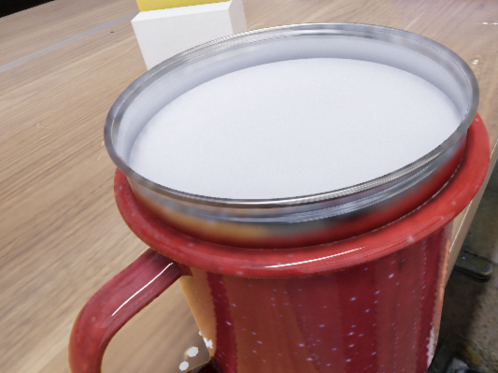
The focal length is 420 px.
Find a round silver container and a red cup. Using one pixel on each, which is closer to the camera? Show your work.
Round silver container: pixel (278, 100), depth ≈ 12.0 cm
Red cup: pixel (374, 337), depth ≈ 9.7 cm
Compare the depths: 9.7 < 12.0
Closer to the camera: red cup
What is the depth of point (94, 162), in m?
0.26
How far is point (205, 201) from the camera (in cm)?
6.9
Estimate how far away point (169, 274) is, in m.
0.09
